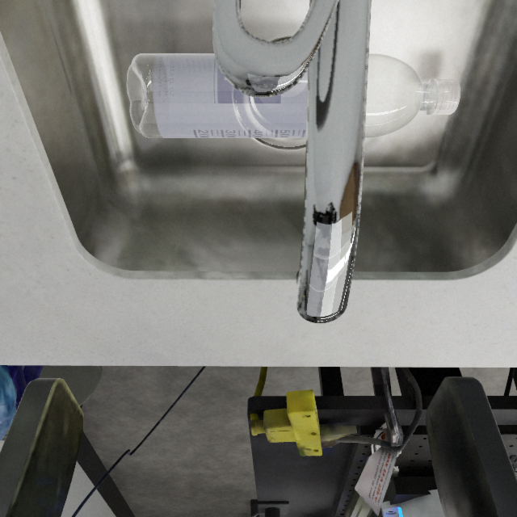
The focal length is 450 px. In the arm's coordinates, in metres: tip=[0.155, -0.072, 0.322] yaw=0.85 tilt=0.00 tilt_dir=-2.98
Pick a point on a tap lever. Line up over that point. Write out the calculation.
Tap lever: pixel (266, 68)
Where the gripper would land: above the image
Offset right in the image ≈ 0.003 m
Offset up in the image ≈ 0.045 m, after correcting for the viewing angle (in raw pixels, the point is below the landing spot)
Image right, in the arm's axes = (cos(yaw), sin(yaw)) = (cos(0.85), sin(0.85)) = (0.660, 0.751)
Image up, in the arm's axes = (-sin(yaw), cos(yaw)) = (-0.751, 0.660)
Move = offset right × image right + offset up × image up = 0.003 × (0.660, 0.751) + 0.045 × (-0.751, 0.660) = (-0.032, 0.032) m
New position = tip + move = (0.155, -0.072) + (-0.032, 0.032) = (0.123, -0.040) m
Length of the move = √((-0.032)² + 0.032²) = 0.045 m
Lined up to begin with (within 0.02 m)? 0.045 ≥ 0.02, so no
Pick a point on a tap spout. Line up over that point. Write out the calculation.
Tap spout: pixel (337, 245)
Where the gripper would land: above the image
Offset right in the image ≈ 0.035 m
Offset up in the image ≈ -0.036 m
Image right, in the arm's axes = (cos(yaw), sin(yaw)) = (cos(0.85), sin(0.85)) = (0.660, 0.751)
Image up, in the arm's axes = (-sin(yaw), cos(yaw)) = (-0.751, 0.660)
Move = offset right × image right + offset up × image up = 0.035 × (0.660, 0.751) + (-0.036) × (-0.751, 0.660) = (0.050, 0.003) m
New position = tip + move = (0.155, -0.072) + (0.050, 0.003) = (0.205, -0.069) m
Length of the move = √(0.050² + 0.003²) = 0.050 m
Lined up to begin with (within 0.02 m)? 0.050 ≥ 0.02, so no
